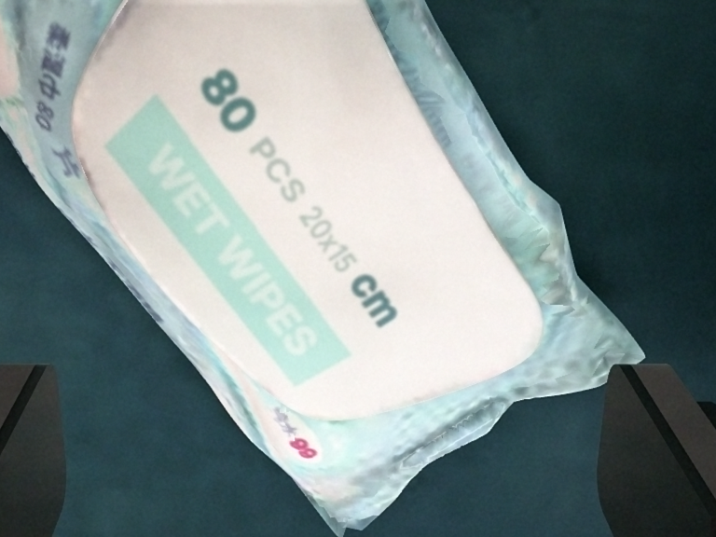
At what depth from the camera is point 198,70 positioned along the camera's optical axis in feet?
0.747

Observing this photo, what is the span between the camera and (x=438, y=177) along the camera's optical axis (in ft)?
0.788

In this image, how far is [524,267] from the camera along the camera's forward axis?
0.844 feet

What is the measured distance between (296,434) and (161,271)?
62 mm

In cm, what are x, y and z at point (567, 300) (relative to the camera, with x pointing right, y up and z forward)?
(5.2, -0.8, 26.7)

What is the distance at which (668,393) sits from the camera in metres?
0.131

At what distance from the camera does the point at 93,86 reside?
228 mm

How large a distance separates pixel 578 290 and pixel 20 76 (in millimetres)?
146

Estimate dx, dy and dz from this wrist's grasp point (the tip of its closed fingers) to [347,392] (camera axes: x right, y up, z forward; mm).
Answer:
(1, -10, 115)

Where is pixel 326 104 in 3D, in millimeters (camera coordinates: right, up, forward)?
(-7, 36, 232)

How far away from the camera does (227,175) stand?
23.7cm

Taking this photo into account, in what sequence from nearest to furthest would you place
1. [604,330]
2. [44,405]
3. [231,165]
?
1. [44,405]
2. [231,165]
3. [604,330]

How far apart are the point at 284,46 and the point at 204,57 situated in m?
0.017

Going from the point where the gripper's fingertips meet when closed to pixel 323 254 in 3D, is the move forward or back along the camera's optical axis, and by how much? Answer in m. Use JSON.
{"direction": "forward", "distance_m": 0.100}

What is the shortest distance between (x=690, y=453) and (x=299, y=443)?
0.172 metres

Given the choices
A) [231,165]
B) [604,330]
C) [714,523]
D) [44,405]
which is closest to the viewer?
[714,523]

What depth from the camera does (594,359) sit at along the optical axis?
285 millimetres

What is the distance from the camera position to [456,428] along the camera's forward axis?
293 millimetres

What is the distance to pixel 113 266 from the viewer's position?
11.48 inches

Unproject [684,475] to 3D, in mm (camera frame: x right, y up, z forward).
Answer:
(35, -22, 114)

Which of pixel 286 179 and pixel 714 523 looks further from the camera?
pixel 286 179

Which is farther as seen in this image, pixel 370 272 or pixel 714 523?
pixel 370 272

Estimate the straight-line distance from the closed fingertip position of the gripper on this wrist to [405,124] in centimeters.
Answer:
10.5

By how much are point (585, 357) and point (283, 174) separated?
0.330 ft

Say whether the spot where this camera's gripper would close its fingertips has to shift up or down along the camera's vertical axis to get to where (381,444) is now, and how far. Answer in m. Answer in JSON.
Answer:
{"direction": "down", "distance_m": 0.026}

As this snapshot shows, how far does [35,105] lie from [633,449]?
16.9 cm

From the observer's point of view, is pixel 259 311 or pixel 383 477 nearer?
pixel 259 311
